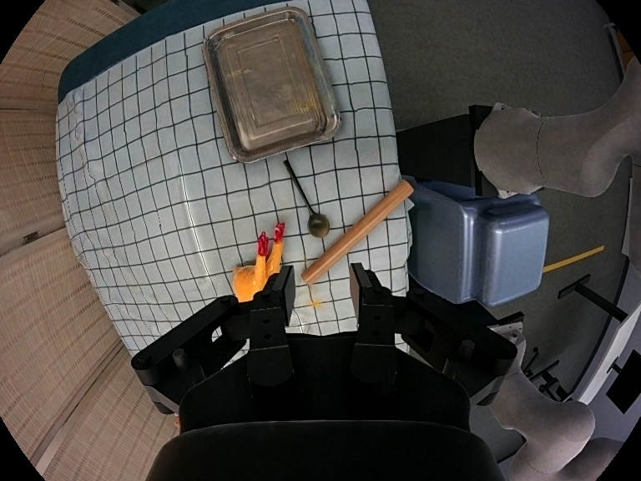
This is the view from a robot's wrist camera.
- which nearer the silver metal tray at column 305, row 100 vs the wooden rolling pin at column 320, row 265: The silver metal tray
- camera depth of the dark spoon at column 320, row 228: 0.41 metres
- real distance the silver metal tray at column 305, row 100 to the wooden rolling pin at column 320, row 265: 0.27 metres
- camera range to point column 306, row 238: 0.42 metres
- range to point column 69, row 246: 0.40 metres
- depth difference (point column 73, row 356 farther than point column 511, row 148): 0.10 metres
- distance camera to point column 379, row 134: 0.37 metres
